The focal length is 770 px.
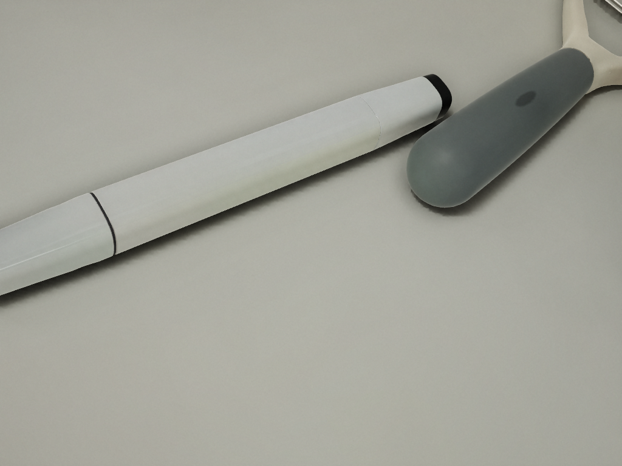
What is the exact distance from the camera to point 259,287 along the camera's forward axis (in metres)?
0.209

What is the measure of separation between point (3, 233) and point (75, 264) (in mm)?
18

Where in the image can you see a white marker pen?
(351,121)

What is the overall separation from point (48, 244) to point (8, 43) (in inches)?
3.17

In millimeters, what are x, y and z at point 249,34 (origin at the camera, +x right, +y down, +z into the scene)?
(-20, -66, 255)

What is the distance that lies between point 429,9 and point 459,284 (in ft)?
0.368

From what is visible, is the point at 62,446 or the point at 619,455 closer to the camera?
the point at 62,446

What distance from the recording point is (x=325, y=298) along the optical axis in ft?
0.694

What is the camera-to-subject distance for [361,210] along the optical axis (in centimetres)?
22.9

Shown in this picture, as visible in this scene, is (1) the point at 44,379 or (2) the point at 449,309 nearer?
(1) the point at 44,379

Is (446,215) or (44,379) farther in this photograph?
(446,215)

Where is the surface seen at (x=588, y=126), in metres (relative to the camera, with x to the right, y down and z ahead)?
(0.097, -0.037, 0.269)

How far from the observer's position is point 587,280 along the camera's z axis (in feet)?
0.770

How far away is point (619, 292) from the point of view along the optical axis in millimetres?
235

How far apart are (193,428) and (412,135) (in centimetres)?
11.8

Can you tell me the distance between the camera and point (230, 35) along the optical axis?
0.829 ft

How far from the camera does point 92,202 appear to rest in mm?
192

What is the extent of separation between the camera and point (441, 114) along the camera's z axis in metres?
0.245
